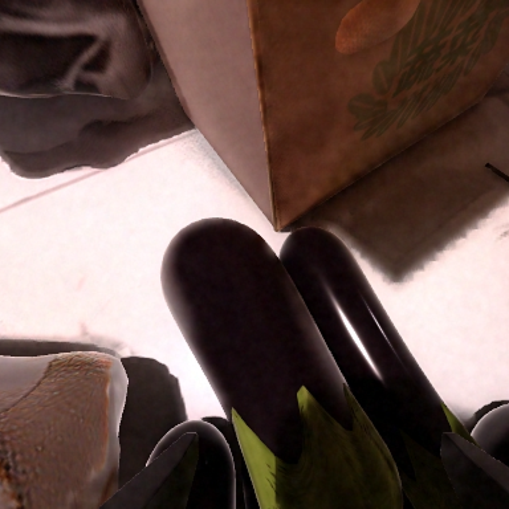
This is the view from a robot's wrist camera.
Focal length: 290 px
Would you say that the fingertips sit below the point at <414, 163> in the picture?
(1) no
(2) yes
2
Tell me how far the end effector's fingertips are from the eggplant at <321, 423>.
9 mm.
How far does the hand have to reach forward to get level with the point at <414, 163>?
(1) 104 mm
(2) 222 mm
2
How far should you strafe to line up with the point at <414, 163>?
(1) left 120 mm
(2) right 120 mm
2
